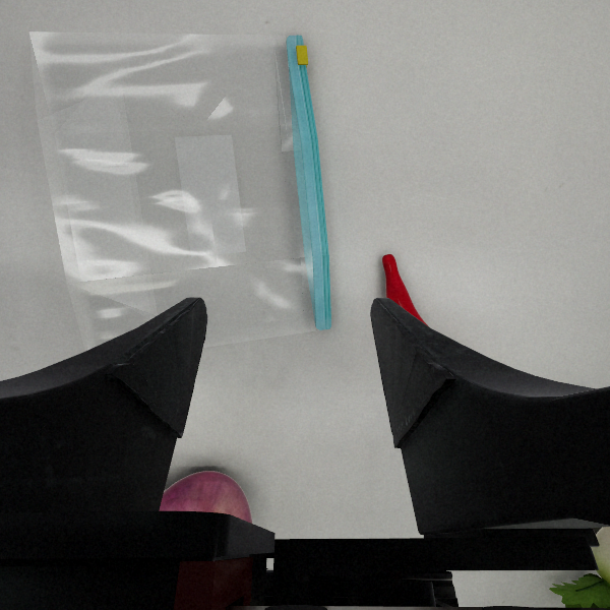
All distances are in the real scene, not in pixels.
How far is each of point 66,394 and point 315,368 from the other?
0.268m

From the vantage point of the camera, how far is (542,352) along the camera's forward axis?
383 millimetres

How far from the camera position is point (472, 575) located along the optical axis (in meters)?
0.392

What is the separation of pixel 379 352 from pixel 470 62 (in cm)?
32.3

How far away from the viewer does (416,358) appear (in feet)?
0.315

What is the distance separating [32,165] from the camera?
267 mm

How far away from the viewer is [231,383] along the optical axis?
1.035ft

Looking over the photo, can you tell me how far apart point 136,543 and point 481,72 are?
0.417 meters

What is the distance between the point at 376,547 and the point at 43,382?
0.231 ft

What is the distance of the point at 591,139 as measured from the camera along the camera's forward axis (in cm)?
36.9

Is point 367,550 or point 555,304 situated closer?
point 367,550

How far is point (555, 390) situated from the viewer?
61 millimetres

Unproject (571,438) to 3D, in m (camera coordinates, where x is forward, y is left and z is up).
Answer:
(0.045, -0.031, -0.016)

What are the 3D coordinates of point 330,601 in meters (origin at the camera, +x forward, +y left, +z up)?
(0.093, -0.006, -0.072)

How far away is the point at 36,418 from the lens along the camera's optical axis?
0.063 meters

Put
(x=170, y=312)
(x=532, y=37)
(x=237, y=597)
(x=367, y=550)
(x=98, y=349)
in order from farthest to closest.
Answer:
(x=532, y=37), (x=170, y=312), (x=98, y=349), (x=367, y=550), (x=237, y=597)

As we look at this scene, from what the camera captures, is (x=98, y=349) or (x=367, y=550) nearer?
(x=367, y=550)

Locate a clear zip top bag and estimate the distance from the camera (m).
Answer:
(158, 146), 0.258 m
